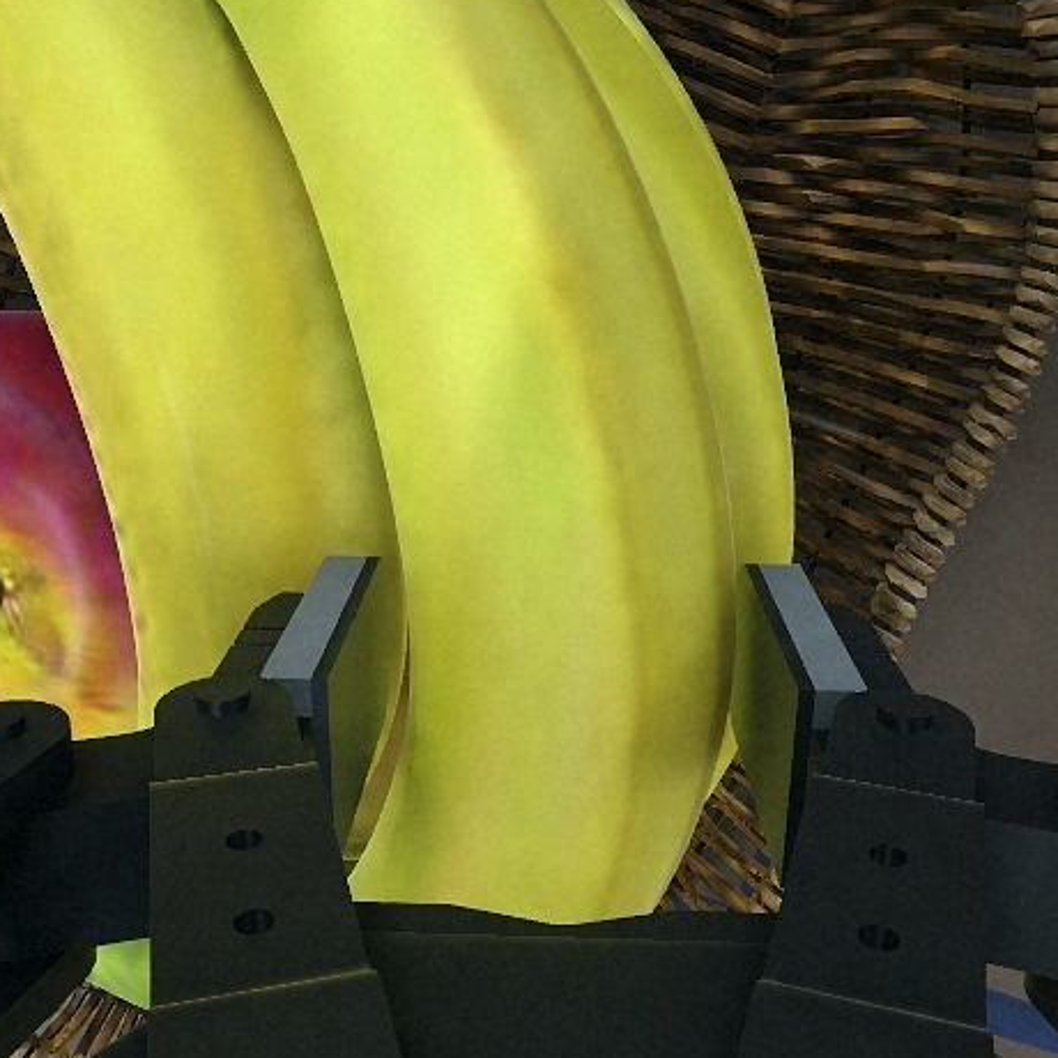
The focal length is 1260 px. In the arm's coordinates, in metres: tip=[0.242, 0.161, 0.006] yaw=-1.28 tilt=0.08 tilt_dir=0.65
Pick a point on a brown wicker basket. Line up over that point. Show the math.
Brown wicker basket: at (987, 408)
Spot straight below the gripper: (562, 610)
Error right in the image ≈ 0.067 m
Error up in the image ≈ 0.022 m
Image right, in the arm's axes = (cos(yaw), sin(yaw)) = (cos(-1.28), sin(-1.28)) = (0.287, -0.958)
Image up, in the arm's axes = (-sin(yaw), cos(yaw)) = (0.958, 0.287)
Move = error right × image right + error up × image up = 0.067 × (0.287, -0.958) + 0.022 × (0.958, 0.287) = (0.040, -0.058) m
Goal = tip + move = (0.242, 0.161) + (0.040, -0.058) = (0.282, 0.103) m
Length of the move = √(0.040² + (-0.058)²) = 0.070 m
Lined up before the move (within 0.02 m)? 0.070 ≥ 0.02, so no
